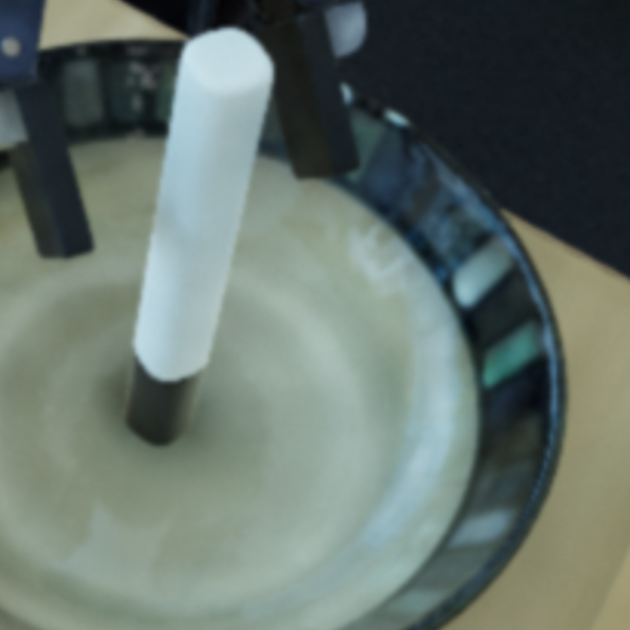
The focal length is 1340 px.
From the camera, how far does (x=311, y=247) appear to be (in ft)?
1.371

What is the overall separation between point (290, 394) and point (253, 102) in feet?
0.462

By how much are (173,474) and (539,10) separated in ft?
4.640

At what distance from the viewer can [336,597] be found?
13.75 inches

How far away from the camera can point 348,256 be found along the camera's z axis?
41.5 cm

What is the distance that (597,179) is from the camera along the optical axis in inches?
60.84

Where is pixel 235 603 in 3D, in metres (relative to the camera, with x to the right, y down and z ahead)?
(-0.021, 0.077, 0.351)

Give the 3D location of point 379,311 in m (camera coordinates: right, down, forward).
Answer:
(0.019, -0.001, 0.409)

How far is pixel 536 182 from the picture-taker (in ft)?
4.997

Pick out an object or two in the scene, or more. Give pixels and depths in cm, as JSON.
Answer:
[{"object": "white marker", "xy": [179, 333], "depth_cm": 33.2}]

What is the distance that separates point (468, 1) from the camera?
1.673m

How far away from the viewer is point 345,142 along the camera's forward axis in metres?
0.316

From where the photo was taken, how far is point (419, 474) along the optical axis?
378 millimetres
